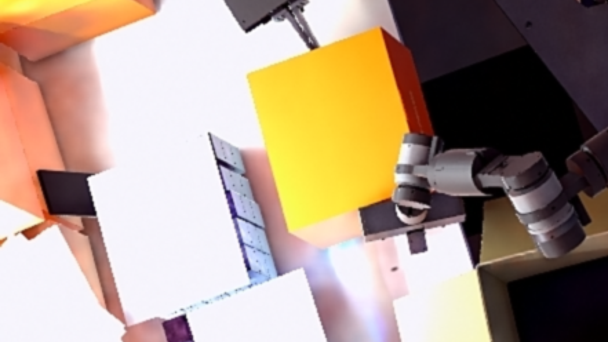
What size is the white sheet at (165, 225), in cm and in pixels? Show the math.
True span ≈ 24.9 cm
Opposite edges: (146, 156), (188, 304)
Apparent span = √((188 − 146)² + (304 − 156)²) = 154 px
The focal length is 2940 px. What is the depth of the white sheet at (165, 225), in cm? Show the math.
Depth = focal length × true span / apparent span = 2940 × 24.9 / 154 = 475.4 cm
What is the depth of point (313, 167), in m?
4.493
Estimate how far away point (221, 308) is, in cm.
455.4
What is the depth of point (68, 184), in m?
4.697
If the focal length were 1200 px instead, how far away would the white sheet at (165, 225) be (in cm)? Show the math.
Depth = focal length × true span / apparent span = 1200 × 24.9 / 154 = 194.0 cm
